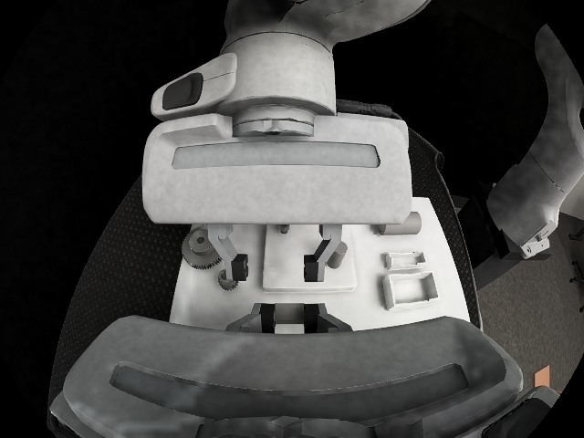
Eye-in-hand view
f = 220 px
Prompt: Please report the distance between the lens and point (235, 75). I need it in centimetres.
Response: Somewhere near 10.7 centimetres.

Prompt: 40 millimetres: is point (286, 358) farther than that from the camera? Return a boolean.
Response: true

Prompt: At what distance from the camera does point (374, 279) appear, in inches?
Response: Roughly 9.9 inches.

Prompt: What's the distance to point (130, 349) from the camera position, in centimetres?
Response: About 6.9 centimetres from the camera.

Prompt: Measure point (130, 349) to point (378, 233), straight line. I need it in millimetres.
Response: The distance is about 298 millimetres.

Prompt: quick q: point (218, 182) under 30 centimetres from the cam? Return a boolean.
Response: true

